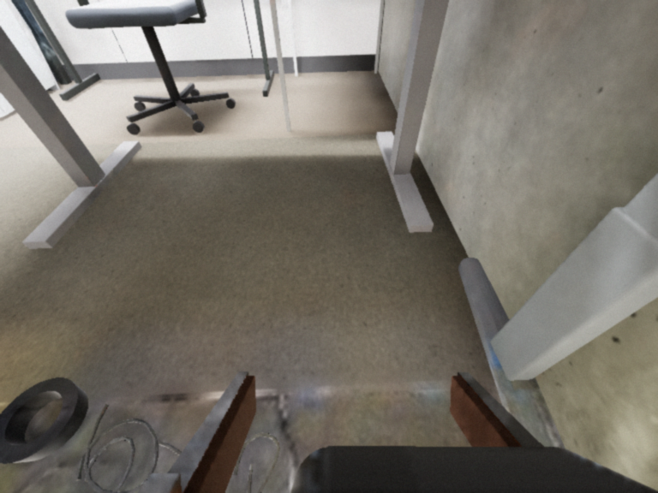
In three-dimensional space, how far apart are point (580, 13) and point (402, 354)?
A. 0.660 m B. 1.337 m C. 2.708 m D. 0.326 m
A
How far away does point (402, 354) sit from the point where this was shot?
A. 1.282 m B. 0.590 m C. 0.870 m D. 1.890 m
B
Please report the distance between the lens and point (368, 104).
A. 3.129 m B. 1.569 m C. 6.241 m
B
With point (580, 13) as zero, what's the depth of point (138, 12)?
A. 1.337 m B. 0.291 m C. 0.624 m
C
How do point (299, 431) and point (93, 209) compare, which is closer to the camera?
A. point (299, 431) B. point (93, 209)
A
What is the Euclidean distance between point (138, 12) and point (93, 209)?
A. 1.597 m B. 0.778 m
B
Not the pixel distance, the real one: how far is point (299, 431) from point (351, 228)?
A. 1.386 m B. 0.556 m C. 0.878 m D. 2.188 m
B
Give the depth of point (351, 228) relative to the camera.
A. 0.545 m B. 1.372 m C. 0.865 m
C
